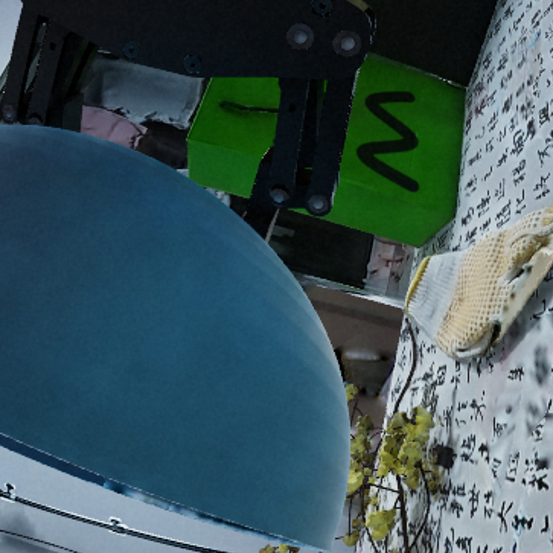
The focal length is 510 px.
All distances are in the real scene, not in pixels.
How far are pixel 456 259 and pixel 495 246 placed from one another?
7.5 cm

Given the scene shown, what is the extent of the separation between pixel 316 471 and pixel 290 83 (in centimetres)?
8.5

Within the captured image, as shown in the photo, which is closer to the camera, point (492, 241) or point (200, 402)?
point (200, 402)

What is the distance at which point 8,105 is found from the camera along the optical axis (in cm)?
12.9

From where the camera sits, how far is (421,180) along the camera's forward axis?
0.483 metres

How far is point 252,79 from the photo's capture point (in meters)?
0.503

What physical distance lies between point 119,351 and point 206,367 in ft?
0.039

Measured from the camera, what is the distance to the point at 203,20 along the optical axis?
10.4 cm

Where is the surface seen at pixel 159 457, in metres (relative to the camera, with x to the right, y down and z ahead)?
(-0.014, 0.021, 0.055)

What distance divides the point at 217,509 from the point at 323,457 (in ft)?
0.083

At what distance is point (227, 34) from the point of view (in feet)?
0.346

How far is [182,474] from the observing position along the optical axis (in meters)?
0.057

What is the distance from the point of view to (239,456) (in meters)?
0.063

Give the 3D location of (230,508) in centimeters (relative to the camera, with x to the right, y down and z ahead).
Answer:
(-0.6, 3.0, 6.0)

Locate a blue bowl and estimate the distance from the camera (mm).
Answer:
(226,410), 63 mm

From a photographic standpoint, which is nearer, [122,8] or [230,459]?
[230,459]

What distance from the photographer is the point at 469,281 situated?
0.356 m

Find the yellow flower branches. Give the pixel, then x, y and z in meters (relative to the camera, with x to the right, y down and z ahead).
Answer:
(413, 434), at (0.096, 0.110, 0.332)

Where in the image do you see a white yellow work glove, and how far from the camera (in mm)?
(451,305), 394 mm

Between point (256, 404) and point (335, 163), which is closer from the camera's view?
point (256, 404)
